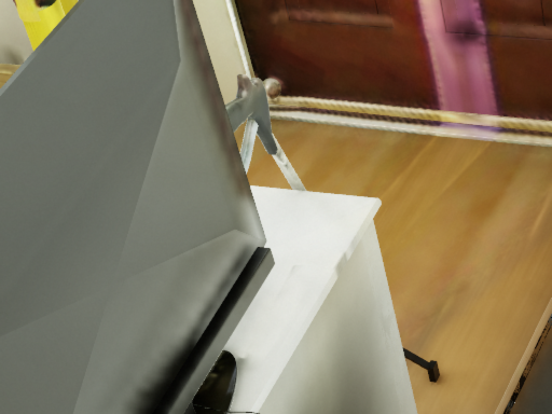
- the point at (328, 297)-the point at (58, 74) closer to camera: the point at (58, 74)
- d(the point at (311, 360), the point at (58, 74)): 2 ft
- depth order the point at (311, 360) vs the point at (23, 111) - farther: the point at (311, 360)
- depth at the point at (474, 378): 10 ft
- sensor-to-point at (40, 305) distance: 6 ft
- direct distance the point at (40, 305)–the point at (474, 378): 4 ft
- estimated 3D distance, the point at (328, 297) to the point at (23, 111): 2 ft
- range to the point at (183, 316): 7 ft
